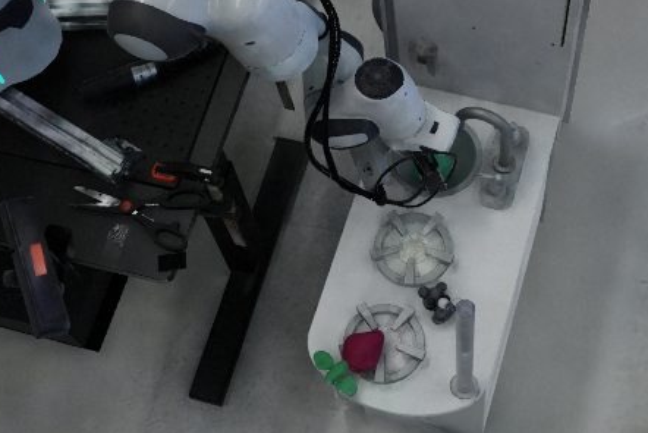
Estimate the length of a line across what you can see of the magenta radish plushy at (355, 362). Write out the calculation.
True span ≈ 10.1 cm
Endpoints: (324, 378), (382, 349)
Span in pixels = sqrt((382 - 324)^2 + (378 - 349)^2) = 65 px
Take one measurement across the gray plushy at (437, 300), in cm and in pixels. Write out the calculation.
True span ≈ 5.7 cm
Endpoints: (431, 287), (447, 319)
Span in pixels = sqrt((447 - 431)^2 + (319 - 287)^2) = 36 px
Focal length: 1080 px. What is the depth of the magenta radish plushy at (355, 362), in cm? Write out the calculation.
Distance from the camera = focal length * true span / span in pixels = 1080 * 10.1 / 65 = 167.8 cm
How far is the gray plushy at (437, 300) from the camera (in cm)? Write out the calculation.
Distance from the camera = focal length * true span / span in pixels = 1080 * 5.7 / 36 = 171.0 cm
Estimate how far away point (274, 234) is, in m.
2.295
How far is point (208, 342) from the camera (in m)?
2.203
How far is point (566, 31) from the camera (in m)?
1.663
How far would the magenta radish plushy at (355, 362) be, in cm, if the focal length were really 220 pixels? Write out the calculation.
Distance from the camera = focal length * true span / span in pixels = 220 * 10.1 / 65 = 34.2 cm
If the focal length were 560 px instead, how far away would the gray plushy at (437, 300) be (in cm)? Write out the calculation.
Distance from the camera = focal length * true span / span in pixels = 560 * 5.7 / 36 = 88.7 cm
